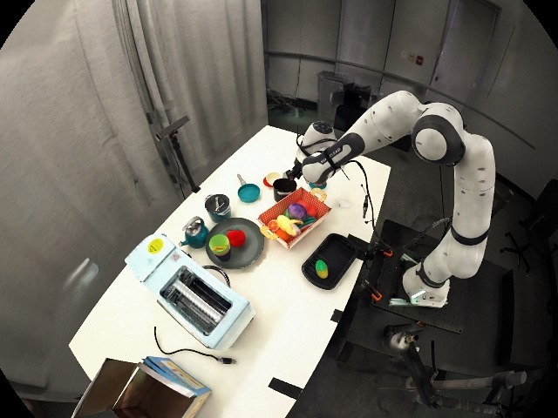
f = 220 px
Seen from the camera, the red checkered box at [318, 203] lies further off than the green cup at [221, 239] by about 13 centimeters.
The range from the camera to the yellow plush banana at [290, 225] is 88 centimeters.
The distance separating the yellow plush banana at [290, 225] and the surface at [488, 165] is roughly 71 centimeters.
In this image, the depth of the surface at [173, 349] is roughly 64 centimeters.
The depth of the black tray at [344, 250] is 91 centimeters.
